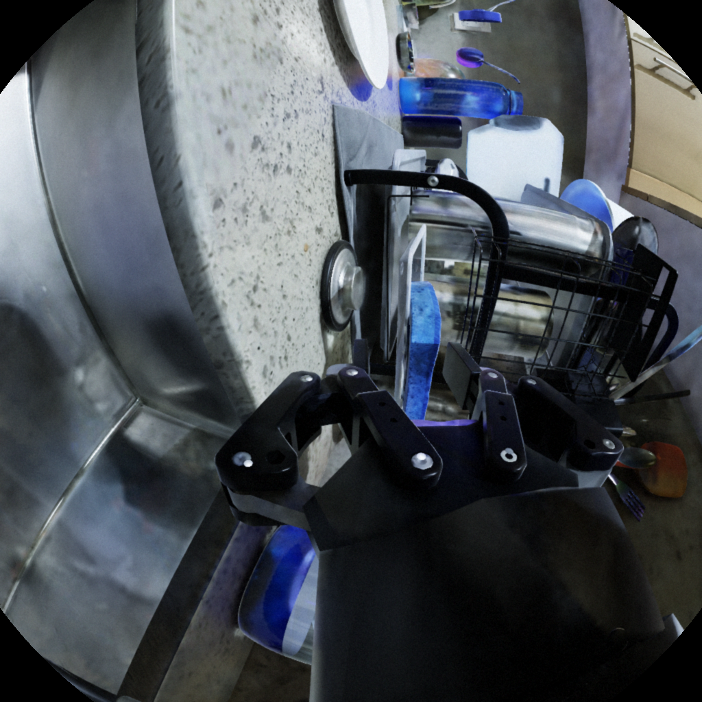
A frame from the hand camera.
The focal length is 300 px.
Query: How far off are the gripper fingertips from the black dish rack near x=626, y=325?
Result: Approximately 24.7cm.
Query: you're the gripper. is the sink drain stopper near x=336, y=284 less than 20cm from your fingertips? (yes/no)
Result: yes
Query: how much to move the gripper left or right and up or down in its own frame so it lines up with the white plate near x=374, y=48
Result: Move the gripper 0.5cm left and 32.2cm up.
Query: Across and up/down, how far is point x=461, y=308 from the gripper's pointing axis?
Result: The gripper should go 8.8cm right and 1.5cm down.
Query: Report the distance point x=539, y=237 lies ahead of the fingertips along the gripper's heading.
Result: That'd be 10.7cm.
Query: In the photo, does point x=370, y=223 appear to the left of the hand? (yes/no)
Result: yes
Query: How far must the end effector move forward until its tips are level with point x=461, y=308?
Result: 15.2cm forward.
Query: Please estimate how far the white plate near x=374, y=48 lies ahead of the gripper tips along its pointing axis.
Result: The white plate near x=374, y=48 is 22.4cm ahead.
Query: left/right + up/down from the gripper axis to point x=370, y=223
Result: The gripper should go 1.0cm left and 7.3cm up.
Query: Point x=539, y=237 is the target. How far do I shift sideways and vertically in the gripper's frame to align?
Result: It's 14.9cm right and 7.5cm up.
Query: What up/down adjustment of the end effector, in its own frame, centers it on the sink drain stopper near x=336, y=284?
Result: Move 2.2cm up.
